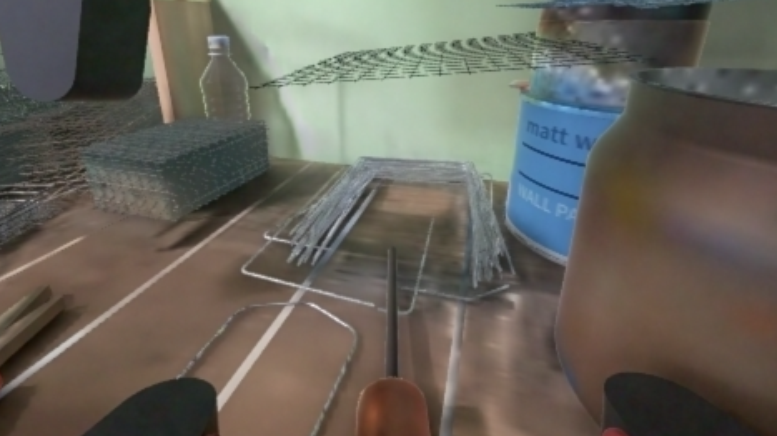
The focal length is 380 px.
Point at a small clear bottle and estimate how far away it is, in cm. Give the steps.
Position in the image: (215, 82)
Edge pixels: (221, 55), (226, 119)
Size in the image = sqrt((226 - 221)^2 + (119 - 55)^2) = 64 px
Real size: about 6.8 cm
Depth = focal length * real size / size in the image = 380 * 6.8 / 64 = 40.4 cm
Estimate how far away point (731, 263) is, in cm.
10.1
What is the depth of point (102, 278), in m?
0.241
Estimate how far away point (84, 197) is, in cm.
35.4
